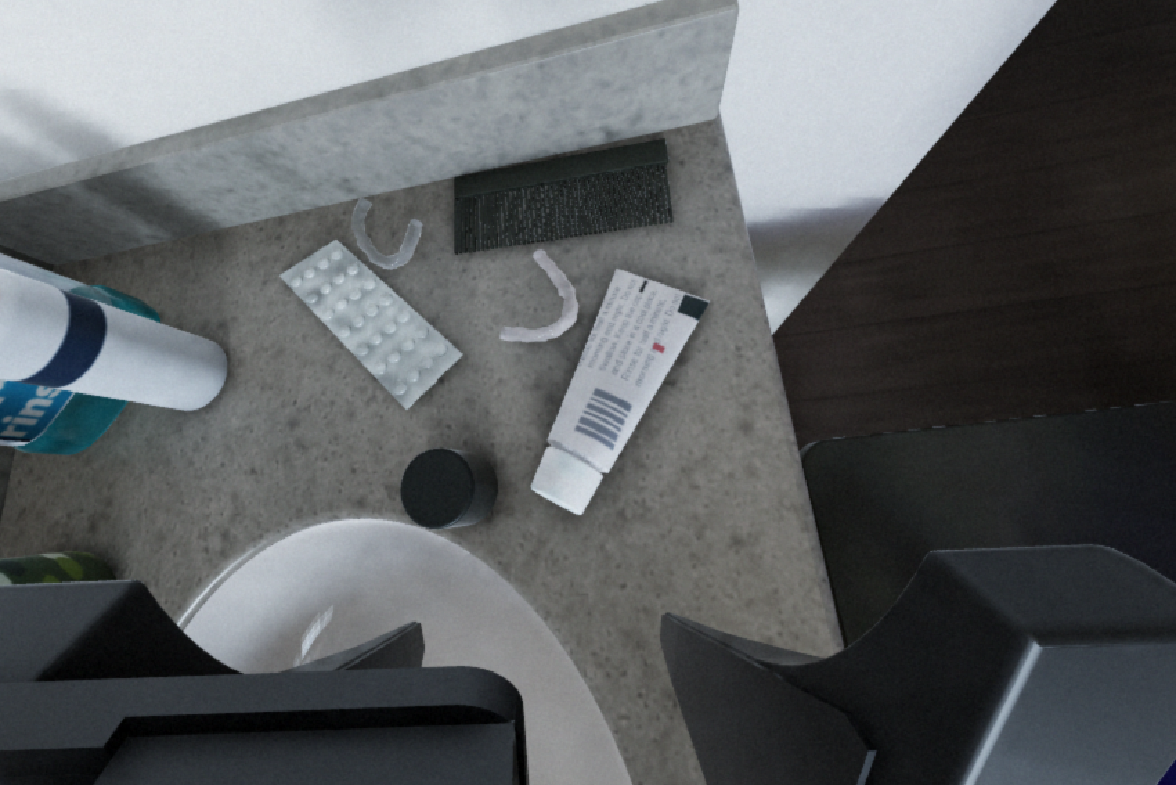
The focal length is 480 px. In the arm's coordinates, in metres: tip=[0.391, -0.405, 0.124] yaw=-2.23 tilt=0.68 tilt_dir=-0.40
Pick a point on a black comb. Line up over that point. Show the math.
Black comb: at (547, 173)
Where the gripper would land: (585, 566)
Error right in the picture ≈ -0.008 m
Error up in the picture ≈ 0.251 m
Picture right, in the arm's axes = (cos(yaw), sin(yaw)) = (cos(-2.23), sin(-2.23)) = (-0.612, -0.790)
Picture up, in the arm's axes = (-sin(yaw), cos(yaw)) = (0.790, -0.612)
Move = error right × picture right + error up × picture up = -0.008 × (-0.612, -0.790) + 0.251 × (0.790, -0.612) = (0.203, -0.147) m
New position = tip + move = (0.391, -0.405) + (0.203, -0.147) = (0.594, -0.552) m
Length of the move = √(0.203² + (-0.147)²) = 0.251 m
Lined up before the move (within 0.02 m)? 0.251 ≥ 0.02, so no
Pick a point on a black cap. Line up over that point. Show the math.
Black cap: at (457, 496)
Where the gripper would land: (585, 566)
Error right in the picture ≈ -0.058 m
Error up in the picture ≈ 0.041 m
Picture right, in the arm's axes = (cos(yaw), sin(yaw)) = (cos(-2.23), sin(-2.23)) = (-0.612, -0.790)
Picture up, in the arm's axes = (-sin(yaw), cos(yaw)) = (0.790, -0.612)
Move = error right × picture right + error up × picture up = -0.058 × (-0.612, -0.790) + 0.041 × (0.790, -0.612) = (0.068, 0.021) m
New position = tip + move = (0.391, -0.405) + (0.068, 0.021) = (0.459, -0.384) m
Length of the move = √(0.068² + 0.021²) = 0.071 m
Lined up before the move (within 0.02 m)? 0.071 ≥ 0.02, so no
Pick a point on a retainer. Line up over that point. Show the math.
Retainer: at (570, 301)
Where the gripper would land: (585, 566)
Error right in the picture ≈ 0.002 m
Error up in the picture ≈ 0.154 m
Picture right, in the arm's axes = (cos(yaw), sin(yaw)) = (cos(-2.23), sin(-2.23)) = (-0.612, -0.790)
Picture up, in the arm's axes = (-sin(yaw), cos(yaw)) = (0.790, -0.612)
Move = error right × picture right + error up × picture up = 0.002 × (-0.612, -0.790) + 0.154 × (0.790, -0.612) = (0.120, -0.096) m
New position = tip + move = (0.391, -0.405) + (0.120, -0.096) = (0.511, -0.501) m
Length of the move = √(0.120² + (-0.096)²) = 0.154 m
Lined up before the move (within 0.02 m)? 0.154 ≥ 0.02, so no
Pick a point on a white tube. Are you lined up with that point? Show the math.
White tube: at (596, 417)
Where the gripper would land: (585, 566)
Error right in the picture ≈ 0.015 m
Error up in the picture ≈ 0.077 m
Picture right, in the arm's axes = (cos(yaw), sin(yaw)) = (cos(-2.23), sin(-2.23)) = (-0.612, -0.790)
Picture up, in the arm's axes = (-sin(yaw), cos(yaw)) = (0.790, -0.612)
Move = error right × picture right + error up × picture up = 0.015 × (-0.612, -0.790) + 0.077 × (0.790, -0.612) = (0.052, -0.059) m
New position = tip + move = (0.391, -0.405) + (0.052, -0.059) = (0.443, -0.464) m
Length of the move = √(0.052² + (-0.059)²) = 0.079 m
Lined up (within 0.02 m)? 0.079 ≥ 0.02, so no
